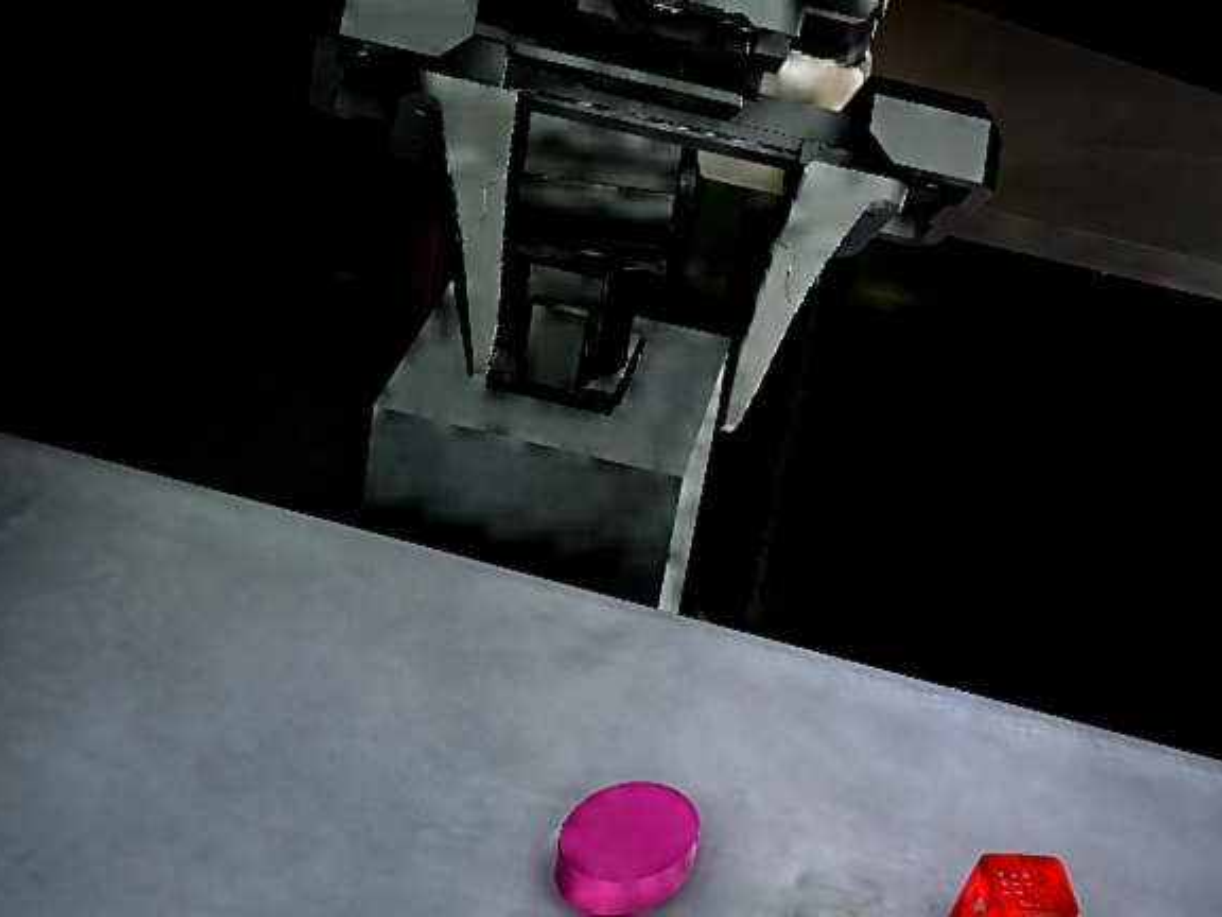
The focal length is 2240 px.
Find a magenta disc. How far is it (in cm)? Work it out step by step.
Pixel: (646, 835)
Endpoints: (558, 848), (695, 848)
Size in the image = 695 - 558 = 137 px
True size ≈ 4.6 cm
Depth = focal length · true size / size in the image = 2240 · 4.6 / 137 = 75.2 cm
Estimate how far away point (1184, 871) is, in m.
0.801
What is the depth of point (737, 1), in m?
0.552
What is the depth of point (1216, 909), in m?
0.786
